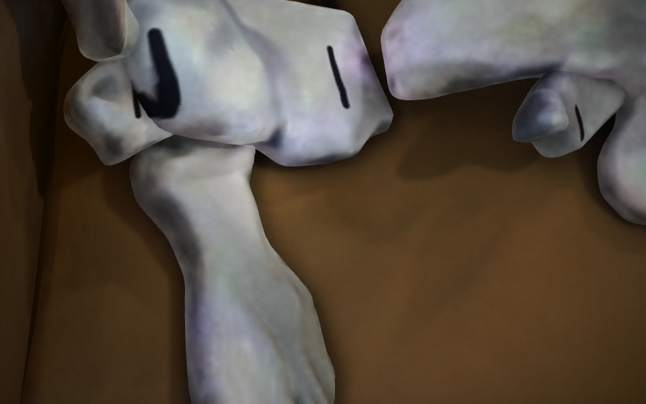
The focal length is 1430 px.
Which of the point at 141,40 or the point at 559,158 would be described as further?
the point at 559,158

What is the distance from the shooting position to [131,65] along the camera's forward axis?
649mm

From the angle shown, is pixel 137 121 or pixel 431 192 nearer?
pixel 137 121

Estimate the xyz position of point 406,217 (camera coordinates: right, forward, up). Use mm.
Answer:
(40, 686, -8)

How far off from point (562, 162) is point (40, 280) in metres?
0.263

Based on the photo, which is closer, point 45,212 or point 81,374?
point 81,374

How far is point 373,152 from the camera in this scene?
0.697m

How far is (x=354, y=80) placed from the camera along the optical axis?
26.83 inches

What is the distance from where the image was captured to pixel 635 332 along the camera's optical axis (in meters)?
0.673

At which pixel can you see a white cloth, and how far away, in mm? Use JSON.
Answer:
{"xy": [225, 42], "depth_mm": 656}

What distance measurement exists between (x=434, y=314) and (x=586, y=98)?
0.406 feet

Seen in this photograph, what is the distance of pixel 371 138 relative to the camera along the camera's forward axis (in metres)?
0.700

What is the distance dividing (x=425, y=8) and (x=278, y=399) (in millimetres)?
191

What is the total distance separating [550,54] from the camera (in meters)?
0.633

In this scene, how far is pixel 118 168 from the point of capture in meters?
0.704

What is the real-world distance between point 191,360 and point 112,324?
0.047 m

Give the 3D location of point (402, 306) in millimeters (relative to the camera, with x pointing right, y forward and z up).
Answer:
(38, 676, -50)

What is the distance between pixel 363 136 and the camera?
0.679 m
